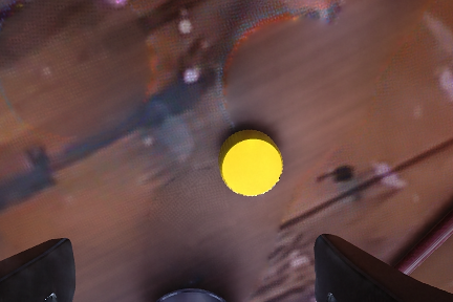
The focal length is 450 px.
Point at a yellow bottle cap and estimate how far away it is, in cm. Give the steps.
Location: (245, 160)
Edge pixels: (250, 130), (250, 196)
Size in pixels = 196 - 130 = 66 px
Actual size ≈ 3.2 cm
Depth = focal length * actual size / size in pixels = 450 * 3.2 / 66 = 21.8 cm
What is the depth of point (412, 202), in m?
0.241
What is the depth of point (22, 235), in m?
0.235
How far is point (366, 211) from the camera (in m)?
0.241
